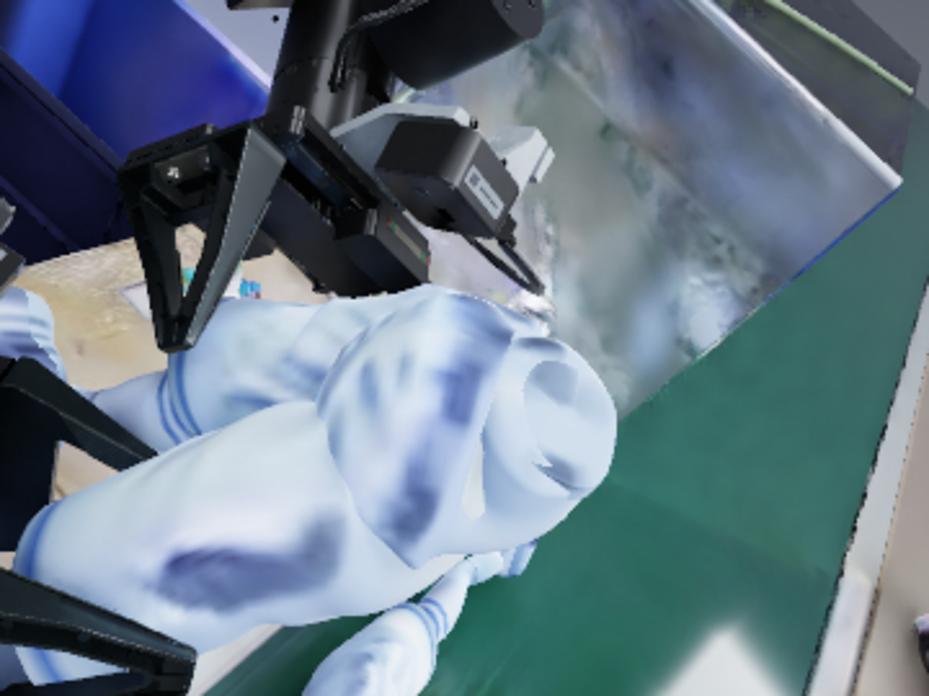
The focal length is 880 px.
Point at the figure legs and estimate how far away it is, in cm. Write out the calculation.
Pixel: (259, 416)
Endpoints: (30, 518), (600, 383)
Size in pixels = √((600 - 30)² + (518 - 383)²) = 586 px
Actual size ≈ 17.4 cm
Depth = focal length · actual size / size in pixels = 880 · 17.4 / 586 = 26.1 cm
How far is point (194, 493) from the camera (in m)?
0.237
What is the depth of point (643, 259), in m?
0.841
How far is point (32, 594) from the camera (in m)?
0.218
